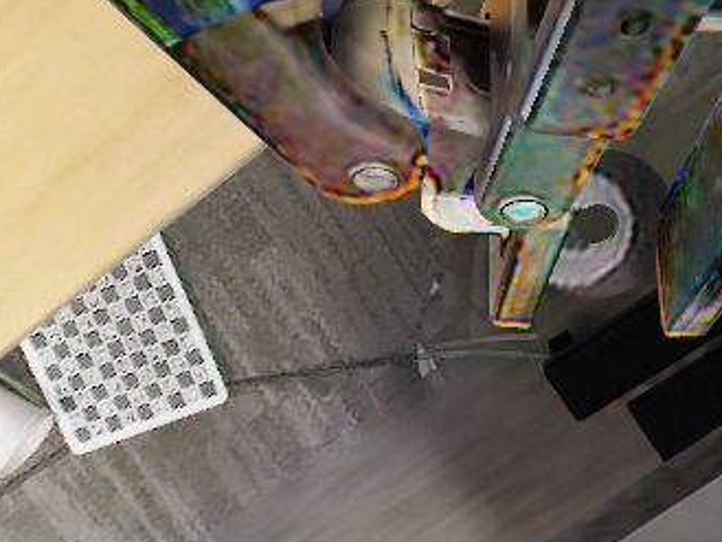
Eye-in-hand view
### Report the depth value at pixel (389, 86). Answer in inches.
It's about 4.6 in away.

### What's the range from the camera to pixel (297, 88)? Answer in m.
It's 0.103 m away.

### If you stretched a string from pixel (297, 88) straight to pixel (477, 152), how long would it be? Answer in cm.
Close to 2.8 cm.

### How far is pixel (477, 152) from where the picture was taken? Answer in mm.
Somewhere near 122 mm.

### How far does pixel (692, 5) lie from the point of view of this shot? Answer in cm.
Around 8.4 cm.

